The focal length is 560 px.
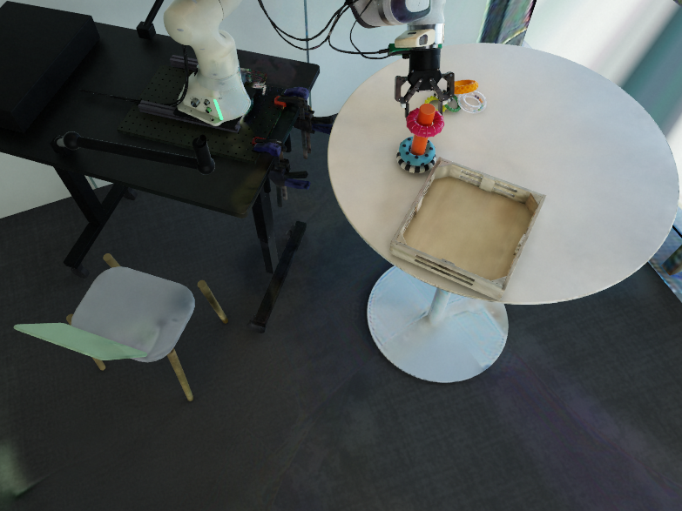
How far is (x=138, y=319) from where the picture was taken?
196.4 centimetres

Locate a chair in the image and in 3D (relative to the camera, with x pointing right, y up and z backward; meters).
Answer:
(149, 328), at (-0.693, -0.266, -1.948)

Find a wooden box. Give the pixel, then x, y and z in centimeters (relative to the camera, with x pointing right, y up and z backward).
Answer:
(491,237), at (37.2, 4.5, -143.3)

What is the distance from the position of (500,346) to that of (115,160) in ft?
5.567

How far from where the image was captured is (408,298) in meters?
2.515

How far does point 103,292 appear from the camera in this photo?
6.629 feet

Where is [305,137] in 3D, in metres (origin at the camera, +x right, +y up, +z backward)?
(-0.117, 0.378, -1.791)

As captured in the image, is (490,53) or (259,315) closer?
(490,53)

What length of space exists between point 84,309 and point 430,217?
1327 mm

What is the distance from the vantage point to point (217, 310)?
229.4cm

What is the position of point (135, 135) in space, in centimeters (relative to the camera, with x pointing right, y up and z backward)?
(-62.1, 36.4, -162.8)

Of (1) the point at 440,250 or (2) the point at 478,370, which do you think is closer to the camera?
(1) the point at 440,250

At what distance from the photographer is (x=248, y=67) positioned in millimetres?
1797

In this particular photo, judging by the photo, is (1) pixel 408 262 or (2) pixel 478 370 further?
(2) pixel 478 370

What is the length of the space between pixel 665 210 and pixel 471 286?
0.550 metres

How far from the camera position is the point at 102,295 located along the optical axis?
2.013 m

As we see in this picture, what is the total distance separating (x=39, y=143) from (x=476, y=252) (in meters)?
1.315

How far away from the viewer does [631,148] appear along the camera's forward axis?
1593mm

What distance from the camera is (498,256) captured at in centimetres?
140.4
